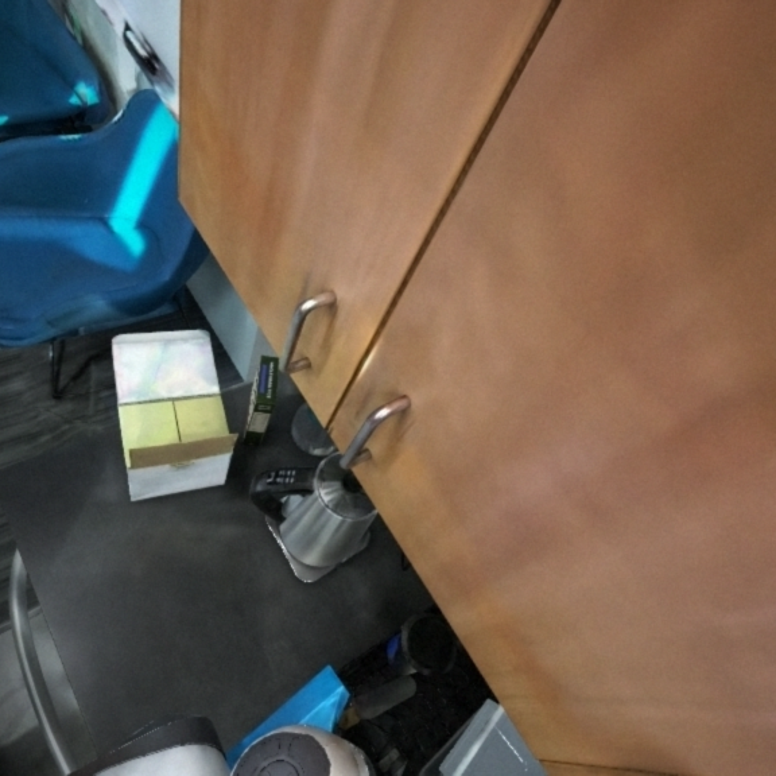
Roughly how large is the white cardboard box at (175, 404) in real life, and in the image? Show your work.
Actual size ≈ 28.3 cm
Opposite edges: (164, 331), (188, 490)
Size in pixels = √((188 - 164)² + (490 - 331)²) = 161 px
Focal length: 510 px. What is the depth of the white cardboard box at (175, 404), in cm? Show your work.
Depth = focal length × actual size / size in pixels = 510 × 28.3 / 161 = 89.6 cm
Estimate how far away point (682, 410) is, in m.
0.226
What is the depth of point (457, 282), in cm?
30.5
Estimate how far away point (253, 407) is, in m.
0.889
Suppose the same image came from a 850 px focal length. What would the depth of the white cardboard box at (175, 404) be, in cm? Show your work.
Depth = focal length × actual size / size in pixels = 850 × 28.3 / 161 = 149.4 cm
